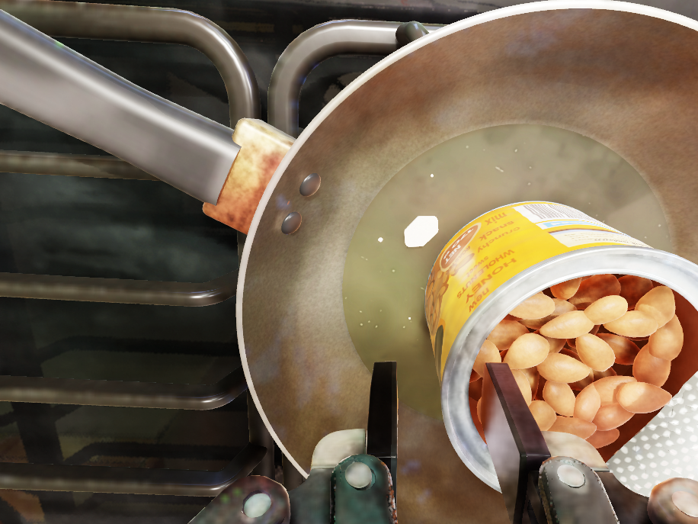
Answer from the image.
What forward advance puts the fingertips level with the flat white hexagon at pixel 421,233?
5.1 cm

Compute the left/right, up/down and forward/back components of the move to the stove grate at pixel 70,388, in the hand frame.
16.8 cm left, then 4.5 cm down, then 5.8 cm forward

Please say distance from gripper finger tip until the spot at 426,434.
7.9 cm

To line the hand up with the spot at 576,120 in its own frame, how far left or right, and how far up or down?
5.4 cm right, then 7.7 cm up

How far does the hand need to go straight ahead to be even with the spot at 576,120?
5.1 cm

